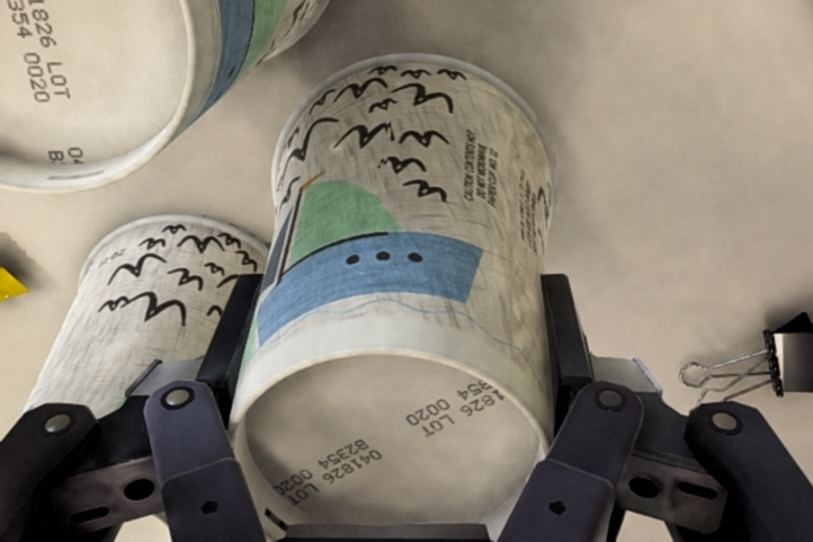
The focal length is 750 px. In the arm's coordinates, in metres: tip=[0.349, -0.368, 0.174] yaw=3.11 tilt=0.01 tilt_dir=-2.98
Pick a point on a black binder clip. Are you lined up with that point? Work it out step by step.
Black binder clip: pixel (806, 353)
Going straight down, the gripper lands at: (408, 139)
Offset right in the image ≈ 0.158 m
Offset up in the image ≈ -0.087 m
Image right, in the arm's axes = (cos(yaw), sin(yaw)) = (cos(3.11), sin(3.11)) = (-1.000, 0.032)
Image up, in the arm's axes = (-sin(yaw), cos(yaw)) = (-0.032, -1.000)
Move = offset right × image right + offset up × image up = 0.158 × (-1.000, 0.032) + (-0.087) × (-0.032, -1.000) = (-0.155, 0.092) m
New position = tip + move = (0.349, -0.368) + (-0.155, 0.092) = (0.194, -0.276) m
Length of the move = √((-0.155)² + 0.092²) = 0.180 m
Lined up (within 0.02 m)? 0.180 ≥ 0.02, so no
